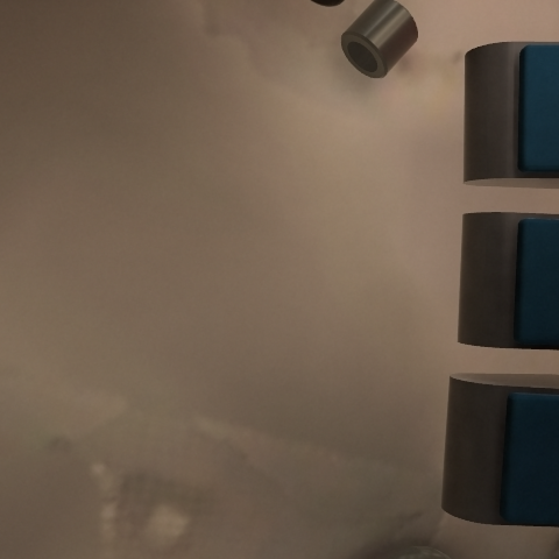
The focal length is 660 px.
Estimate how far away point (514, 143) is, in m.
0.119
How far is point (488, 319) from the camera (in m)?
0.119
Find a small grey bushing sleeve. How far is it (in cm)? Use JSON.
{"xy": [380, 27], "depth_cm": 13.3}
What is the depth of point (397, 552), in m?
0.156
